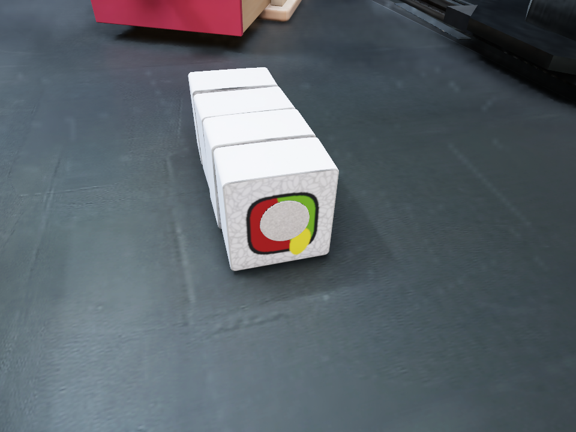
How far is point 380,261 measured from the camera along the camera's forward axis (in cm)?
15.3

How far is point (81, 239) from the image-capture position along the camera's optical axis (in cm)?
15.8

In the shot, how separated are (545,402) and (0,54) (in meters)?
0.369

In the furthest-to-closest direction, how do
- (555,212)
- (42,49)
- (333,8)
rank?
1. (333,8)
2. (42,49)
3. (555,212)

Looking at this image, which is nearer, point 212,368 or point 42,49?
point 212,368

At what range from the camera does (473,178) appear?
197 mm

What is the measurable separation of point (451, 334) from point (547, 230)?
76 mm

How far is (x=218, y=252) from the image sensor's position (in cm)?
15.5

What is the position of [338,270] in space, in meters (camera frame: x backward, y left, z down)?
(-0.148, -0.018, 0.020)

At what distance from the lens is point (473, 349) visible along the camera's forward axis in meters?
0.124

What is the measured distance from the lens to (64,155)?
0.203 metres

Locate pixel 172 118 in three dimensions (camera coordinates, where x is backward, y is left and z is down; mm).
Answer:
(-235, 64, -54)

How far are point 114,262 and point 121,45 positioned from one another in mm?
237

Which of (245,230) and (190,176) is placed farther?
(190,176)

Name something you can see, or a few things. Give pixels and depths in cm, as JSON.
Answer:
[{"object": "white segmented block", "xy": [252, 185], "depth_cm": 12.6}]

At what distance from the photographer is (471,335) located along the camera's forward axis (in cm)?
12.8

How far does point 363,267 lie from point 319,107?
0.134m

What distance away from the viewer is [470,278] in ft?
0.481
